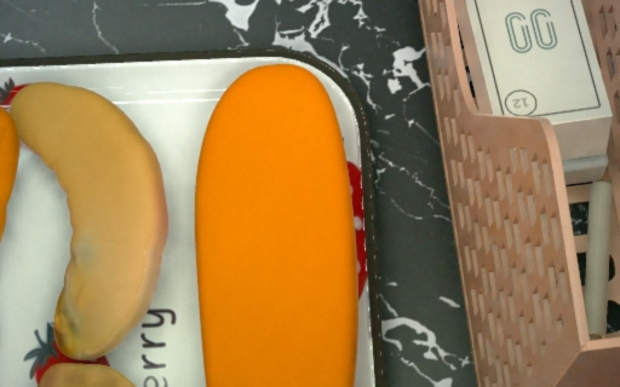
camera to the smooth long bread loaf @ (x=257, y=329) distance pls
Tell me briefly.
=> Estimated at 1061 mm.
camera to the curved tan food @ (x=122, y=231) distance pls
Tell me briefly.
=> Estimated at 1074 mm.
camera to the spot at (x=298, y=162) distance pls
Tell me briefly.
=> Estimated at 1080 mm.
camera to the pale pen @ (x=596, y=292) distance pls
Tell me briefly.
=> Estimated at 1103 mm.
